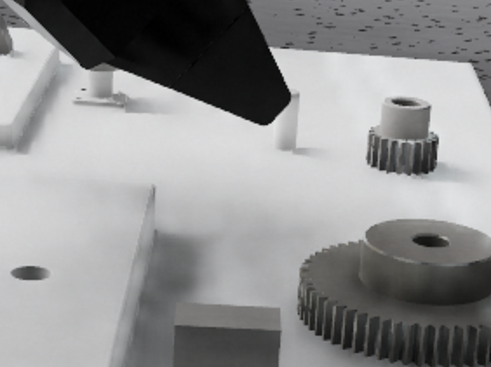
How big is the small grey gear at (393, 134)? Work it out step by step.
True size ≈ 2.2 cm
Endpoints: (369, 132), (438, 138)
Size in pixels = √((438 − 369)² + (138 − 132)²) = 69 px
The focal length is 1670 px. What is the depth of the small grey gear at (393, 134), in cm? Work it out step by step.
Distance = focal length × true size / size in pixels = 1670 × 2.2 / 69 = 53.2 cm
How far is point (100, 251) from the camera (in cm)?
39.7
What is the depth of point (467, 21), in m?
0.793
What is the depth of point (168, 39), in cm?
39.6
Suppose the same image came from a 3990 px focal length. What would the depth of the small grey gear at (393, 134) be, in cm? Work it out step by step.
Distance = focal length × true size / size in pixels = 3990 × 2.2 / 69 = 127.2 cm
